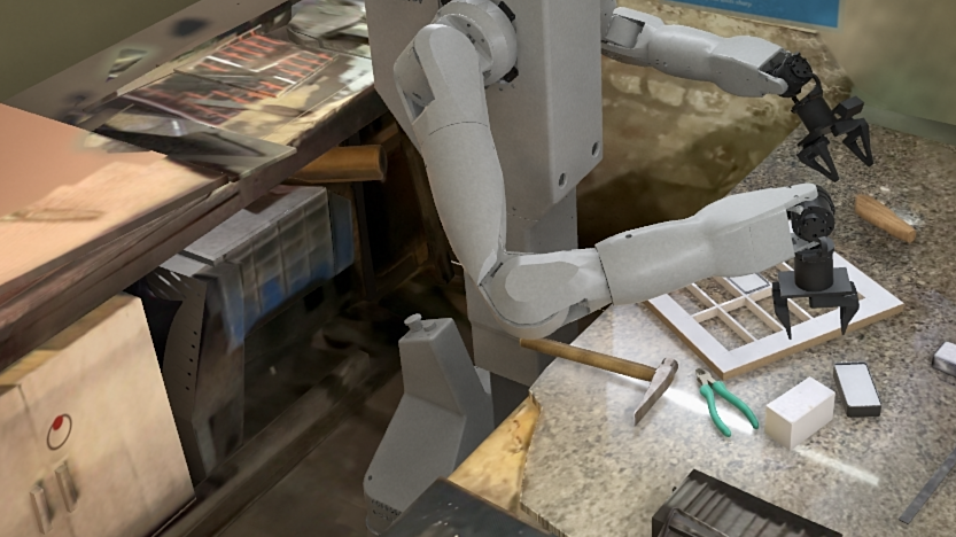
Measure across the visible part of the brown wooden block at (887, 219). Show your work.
Physical span ~ 13.5 cm
Opposite edges: (855, 201), (915, 235)
Apparent span = sqrt((915 - 855)**2 + (235 - 201)**2) = 69 px
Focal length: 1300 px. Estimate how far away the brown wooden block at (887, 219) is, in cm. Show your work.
Depth = focal length * physical span / apparent span = 1300 * 13.5 / 69 = 254.3 cm
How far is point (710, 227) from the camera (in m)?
1.877
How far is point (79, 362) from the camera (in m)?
2.815
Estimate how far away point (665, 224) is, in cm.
190.6
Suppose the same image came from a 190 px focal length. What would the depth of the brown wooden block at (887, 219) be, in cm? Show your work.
Depth = focal length * physical span / apparent span = 190 * 13.5 / 69 = 37.2 cm
